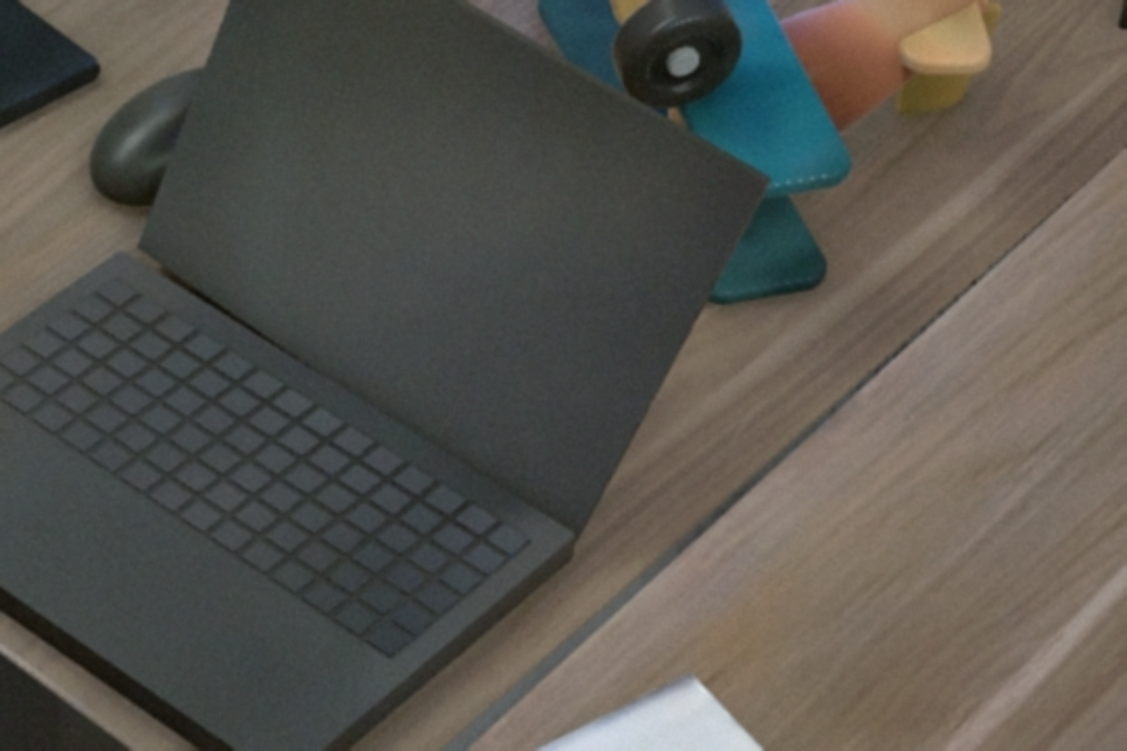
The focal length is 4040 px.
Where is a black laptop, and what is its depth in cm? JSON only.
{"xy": [245, 539], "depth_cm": 196.9}
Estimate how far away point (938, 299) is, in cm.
215.2
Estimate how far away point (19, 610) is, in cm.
193.8
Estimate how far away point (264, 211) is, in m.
2.079
